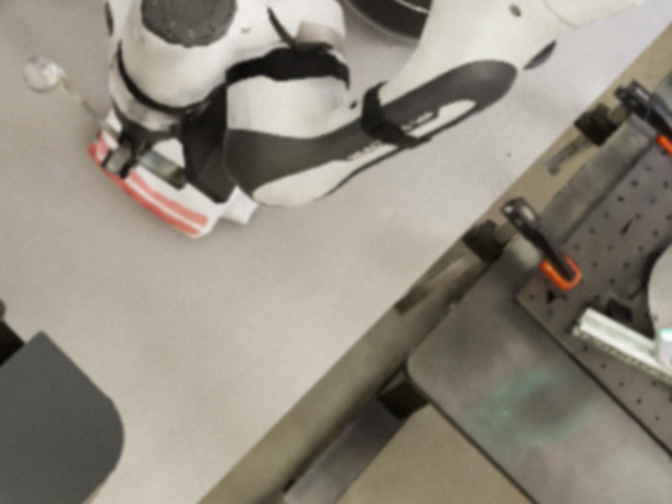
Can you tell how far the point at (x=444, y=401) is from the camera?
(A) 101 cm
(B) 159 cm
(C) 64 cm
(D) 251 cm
(B)
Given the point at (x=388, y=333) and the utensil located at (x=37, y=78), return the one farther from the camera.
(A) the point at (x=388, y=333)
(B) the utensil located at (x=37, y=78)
(A)
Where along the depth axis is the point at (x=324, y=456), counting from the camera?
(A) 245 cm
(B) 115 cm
(A)
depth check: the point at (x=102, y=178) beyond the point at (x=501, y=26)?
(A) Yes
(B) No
(A)
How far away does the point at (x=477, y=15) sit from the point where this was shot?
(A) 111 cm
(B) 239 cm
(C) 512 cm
(A)
